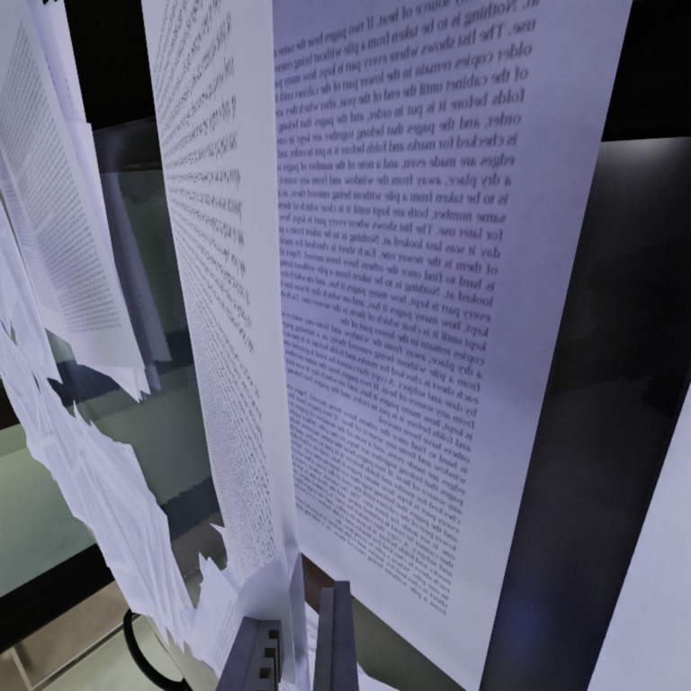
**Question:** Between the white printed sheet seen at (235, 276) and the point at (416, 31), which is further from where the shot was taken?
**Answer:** point at (416, 31)

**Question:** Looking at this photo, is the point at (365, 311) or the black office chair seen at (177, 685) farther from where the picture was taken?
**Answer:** black office chair seen at (177, 685)

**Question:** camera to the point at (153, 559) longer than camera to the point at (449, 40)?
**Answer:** yes

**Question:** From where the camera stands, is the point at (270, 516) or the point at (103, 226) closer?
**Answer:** point at (270, 516)

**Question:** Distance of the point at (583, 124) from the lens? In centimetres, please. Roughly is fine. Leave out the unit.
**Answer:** 9

